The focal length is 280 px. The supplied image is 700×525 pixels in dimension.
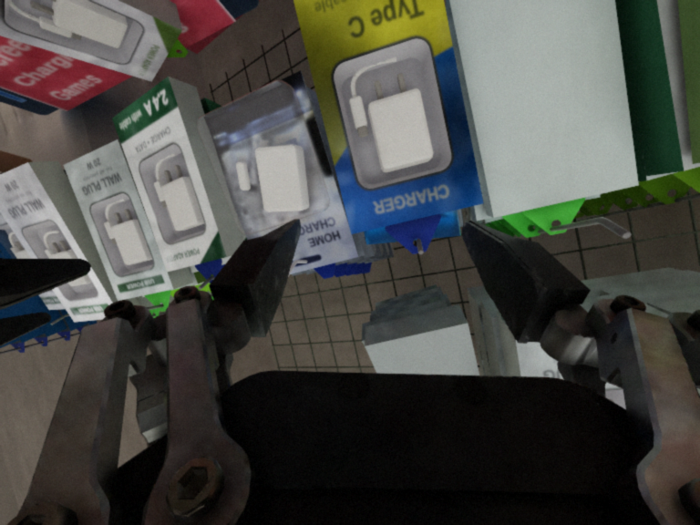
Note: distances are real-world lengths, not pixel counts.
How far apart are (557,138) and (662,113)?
5.0 cm

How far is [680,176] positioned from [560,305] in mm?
222

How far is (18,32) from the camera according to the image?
0.786 feet

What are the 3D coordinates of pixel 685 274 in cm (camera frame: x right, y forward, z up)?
(30.9, 25.4, -1.1)

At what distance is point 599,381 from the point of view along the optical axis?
0.066 meters

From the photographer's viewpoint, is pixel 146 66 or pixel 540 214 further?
pixel 146 66

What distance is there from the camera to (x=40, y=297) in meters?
0.429

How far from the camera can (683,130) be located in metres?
0.157

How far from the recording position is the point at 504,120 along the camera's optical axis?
194 mm

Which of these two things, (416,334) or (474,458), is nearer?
(474,458)

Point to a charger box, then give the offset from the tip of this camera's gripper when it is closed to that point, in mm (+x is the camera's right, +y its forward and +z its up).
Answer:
(136, 275), offset (-255, 178, -34)

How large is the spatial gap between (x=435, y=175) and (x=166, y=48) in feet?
1.037

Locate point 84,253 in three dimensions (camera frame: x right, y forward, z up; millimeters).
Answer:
(-318, 330, 10)

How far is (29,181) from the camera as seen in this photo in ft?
1.005

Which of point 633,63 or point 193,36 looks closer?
point 633,63

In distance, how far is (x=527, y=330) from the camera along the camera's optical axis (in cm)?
8.0

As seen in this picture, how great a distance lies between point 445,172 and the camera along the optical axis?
18.4 cm

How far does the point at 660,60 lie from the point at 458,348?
0.741 ft
